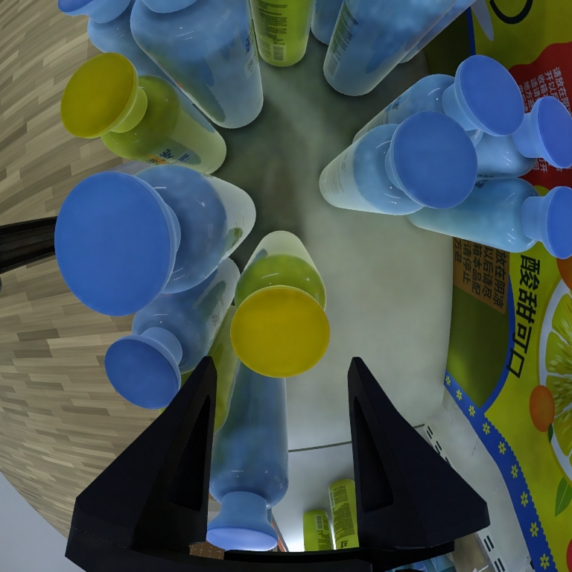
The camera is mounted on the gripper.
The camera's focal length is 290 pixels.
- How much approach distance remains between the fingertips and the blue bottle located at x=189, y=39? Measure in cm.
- 7.3 centimetres along the approach axis.
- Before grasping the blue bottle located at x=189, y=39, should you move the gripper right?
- Nope.
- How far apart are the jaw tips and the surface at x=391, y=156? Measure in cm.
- Looks like 9.3 centimetres.
